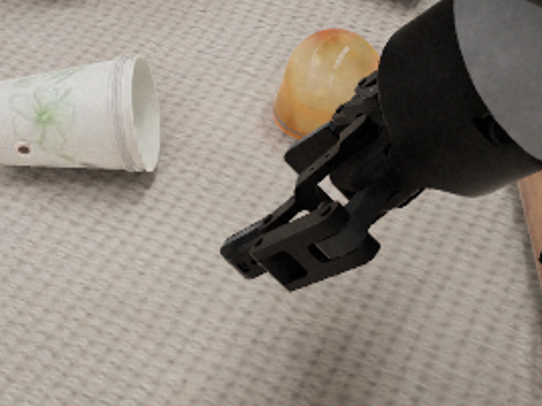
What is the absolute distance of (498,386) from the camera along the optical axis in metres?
0.500

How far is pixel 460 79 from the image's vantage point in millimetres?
337

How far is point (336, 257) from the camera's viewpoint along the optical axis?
374 millimetres

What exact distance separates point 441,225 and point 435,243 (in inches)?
0.64

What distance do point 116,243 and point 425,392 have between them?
203 millimetres

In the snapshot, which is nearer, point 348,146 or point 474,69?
point 474,69

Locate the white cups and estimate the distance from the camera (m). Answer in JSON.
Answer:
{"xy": [79, 128], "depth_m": 0.576}

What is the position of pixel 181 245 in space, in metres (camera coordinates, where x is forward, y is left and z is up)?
(0.573, 0.053, -0.025)

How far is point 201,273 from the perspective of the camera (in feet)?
1.826

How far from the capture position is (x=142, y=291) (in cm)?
54.7

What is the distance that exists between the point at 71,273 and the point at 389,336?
0.607 feet

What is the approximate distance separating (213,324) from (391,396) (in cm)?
10.5

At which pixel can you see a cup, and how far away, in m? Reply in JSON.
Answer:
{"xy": [144, 102], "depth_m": 0.634}

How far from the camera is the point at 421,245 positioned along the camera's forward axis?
573mm

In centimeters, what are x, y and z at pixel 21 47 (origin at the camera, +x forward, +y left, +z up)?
(72.0, 18.3, 11.3)

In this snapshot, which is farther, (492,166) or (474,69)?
(492,166)

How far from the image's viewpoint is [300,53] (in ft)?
2.058

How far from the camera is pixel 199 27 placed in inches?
29.08

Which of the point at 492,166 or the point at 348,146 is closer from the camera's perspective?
the point at 492,166
